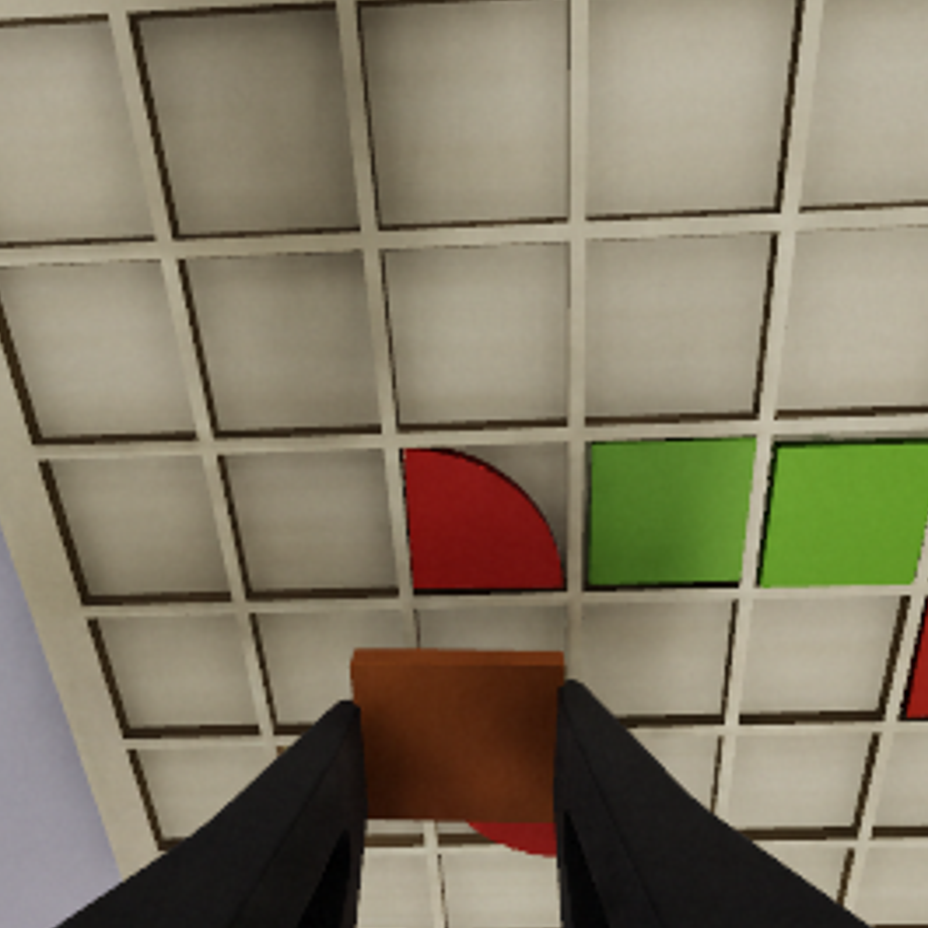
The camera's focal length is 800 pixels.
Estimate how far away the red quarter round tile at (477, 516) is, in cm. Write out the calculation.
Actual span ≈ 2.1 cm
Edge pixels: (410, 516), (545, 516)
Span in pixels = 545 - 410 = 135 px
Distance from the camera = focal length × actual span / span in pixels = 800 × 2.1 / 135 = 12.4 cm
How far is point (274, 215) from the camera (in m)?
0.110
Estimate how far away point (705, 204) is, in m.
0.109
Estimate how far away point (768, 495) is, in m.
0.125
